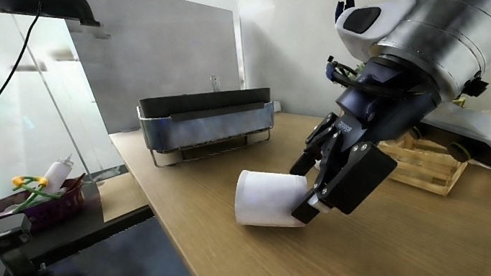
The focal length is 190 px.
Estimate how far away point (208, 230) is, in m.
0.245
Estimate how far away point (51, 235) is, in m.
0.540
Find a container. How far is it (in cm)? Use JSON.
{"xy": [55, 174], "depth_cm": 61.2}
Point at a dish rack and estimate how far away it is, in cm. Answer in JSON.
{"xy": [231, 123], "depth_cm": 42.7}
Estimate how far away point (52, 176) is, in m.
0.607
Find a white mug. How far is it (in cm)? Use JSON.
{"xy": [272, 191], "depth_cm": 21.5}
